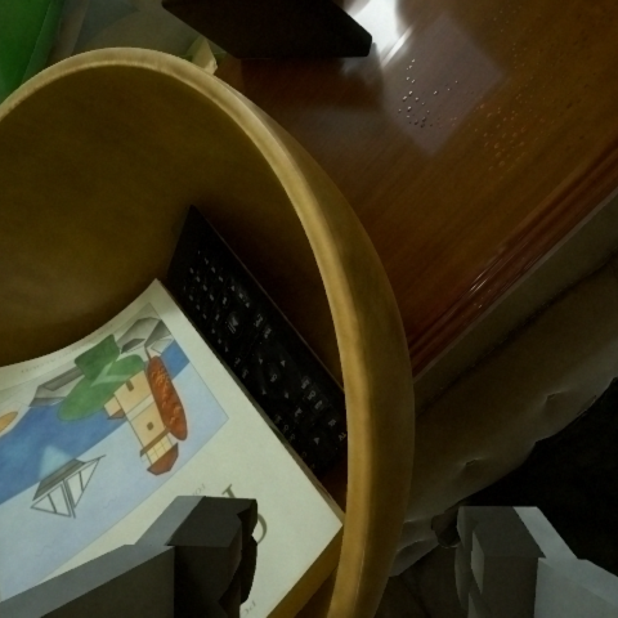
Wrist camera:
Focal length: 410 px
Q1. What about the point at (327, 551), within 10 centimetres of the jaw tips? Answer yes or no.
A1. yes

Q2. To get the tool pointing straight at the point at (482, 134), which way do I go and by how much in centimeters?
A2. right: 6.4, then up: 12.7

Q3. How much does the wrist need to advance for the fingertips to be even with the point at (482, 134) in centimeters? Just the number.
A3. 14.5

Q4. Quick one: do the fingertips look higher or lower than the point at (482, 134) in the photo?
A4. lower

